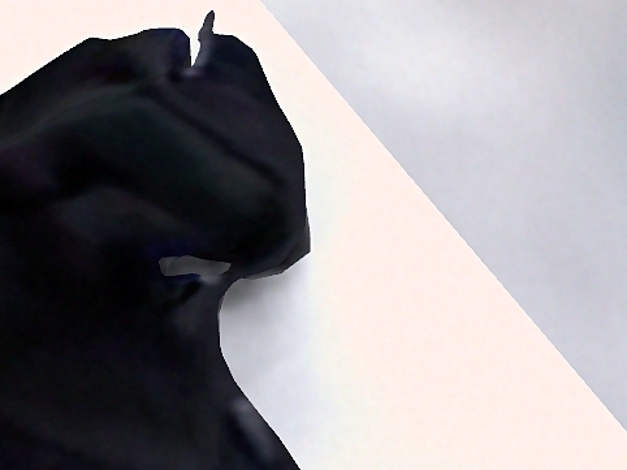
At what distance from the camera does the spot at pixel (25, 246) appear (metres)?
roughly 1.96 m
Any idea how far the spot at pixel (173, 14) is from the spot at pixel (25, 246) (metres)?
roughly 0.25 m
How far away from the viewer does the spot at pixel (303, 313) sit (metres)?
roughly 2.02 m
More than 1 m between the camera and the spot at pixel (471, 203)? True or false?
true
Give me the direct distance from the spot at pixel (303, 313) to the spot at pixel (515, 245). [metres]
roughly 0.26 m
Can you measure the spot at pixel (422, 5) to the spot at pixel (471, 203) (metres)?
roughly 0.19 m
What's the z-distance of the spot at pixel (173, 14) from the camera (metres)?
roughly 2.14 m
